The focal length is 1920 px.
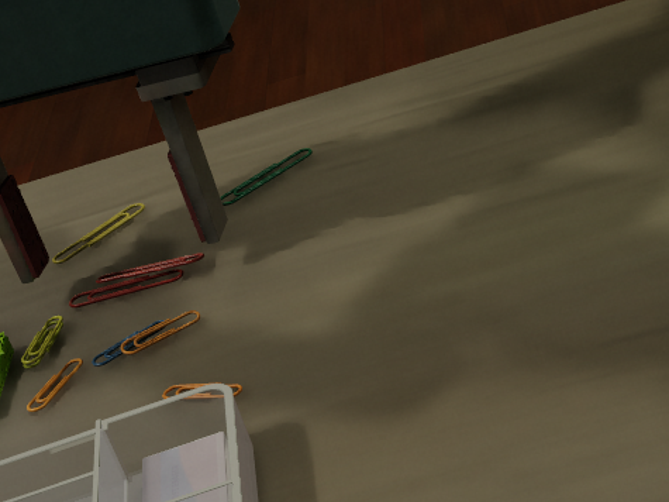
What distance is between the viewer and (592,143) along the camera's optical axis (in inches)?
29.58

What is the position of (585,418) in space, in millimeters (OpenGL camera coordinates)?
(77, -51, -588)

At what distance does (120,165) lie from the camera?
89.1 centimetres

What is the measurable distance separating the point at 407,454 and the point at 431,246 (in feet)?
0.44

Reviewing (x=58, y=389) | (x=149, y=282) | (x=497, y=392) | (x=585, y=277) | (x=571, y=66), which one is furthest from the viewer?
(x=571, y=66)

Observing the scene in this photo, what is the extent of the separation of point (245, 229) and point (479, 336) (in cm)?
16.5

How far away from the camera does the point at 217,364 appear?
69.5 cm

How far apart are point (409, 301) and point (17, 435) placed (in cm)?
15.0

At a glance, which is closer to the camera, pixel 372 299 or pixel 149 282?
pixel 372 299

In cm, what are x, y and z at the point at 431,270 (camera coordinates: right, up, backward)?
(3.6, -0.7, -70.4)

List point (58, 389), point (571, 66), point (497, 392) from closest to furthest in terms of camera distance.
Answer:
1. point (497, 392)
2. point (58, 389)
3. point (571, 66)

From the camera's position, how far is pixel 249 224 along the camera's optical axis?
2.588 feet

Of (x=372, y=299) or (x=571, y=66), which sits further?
(x=571, y=66)

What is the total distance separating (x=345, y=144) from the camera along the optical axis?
0.83 m

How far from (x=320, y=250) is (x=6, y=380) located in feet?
0.43

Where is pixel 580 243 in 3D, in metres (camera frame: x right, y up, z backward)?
(0.088, 0.003, -0.684)

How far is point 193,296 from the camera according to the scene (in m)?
0.75

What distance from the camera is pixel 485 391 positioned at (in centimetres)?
62.0

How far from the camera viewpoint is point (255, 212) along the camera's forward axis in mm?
798

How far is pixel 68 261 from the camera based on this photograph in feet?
2.68

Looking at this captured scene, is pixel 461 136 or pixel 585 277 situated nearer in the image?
pixel 585 277

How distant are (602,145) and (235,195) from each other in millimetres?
162

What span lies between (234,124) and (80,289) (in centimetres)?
13.8
